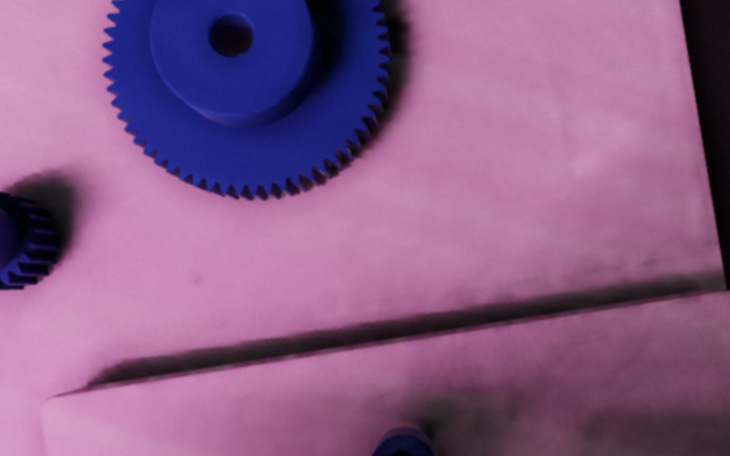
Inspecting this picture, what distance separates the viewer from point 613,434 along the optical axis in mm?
135

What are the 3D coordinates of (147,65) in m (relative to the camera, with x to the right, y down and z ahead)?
(-0.046, -0.035, 0.155)

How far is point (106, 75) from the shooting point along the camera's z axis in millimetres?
156

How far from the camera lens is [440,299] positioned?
15.4 cm

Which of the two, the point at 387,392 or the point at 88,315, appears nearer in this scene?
the point at 387,392

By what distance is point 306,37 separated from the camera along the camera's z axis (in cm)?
14.1

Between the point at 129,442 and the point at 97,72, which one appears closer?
the point at 129,442

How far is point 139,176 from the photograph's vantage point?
0.537 ft

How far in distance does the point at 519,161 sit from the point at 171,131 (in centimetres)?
7.7

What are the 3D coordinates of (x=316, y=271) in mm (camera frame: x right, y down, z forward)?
(-11, 10, 158)

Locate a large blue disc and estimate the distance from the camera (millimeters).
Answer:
(290, 81), 141 millimeters

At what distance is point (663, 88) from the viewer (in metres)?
0.15

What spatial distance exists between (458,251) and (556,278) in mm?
23

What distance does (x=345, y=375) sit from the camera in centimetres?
14.2

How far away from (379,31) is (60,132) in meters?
0.08

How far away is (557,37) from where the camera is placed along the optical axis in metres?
0.16

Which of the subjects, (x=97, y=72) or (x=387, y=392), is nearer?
(x=387, y=392)

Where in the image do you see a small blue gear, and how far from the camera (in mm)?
[15, 230], 153 mm
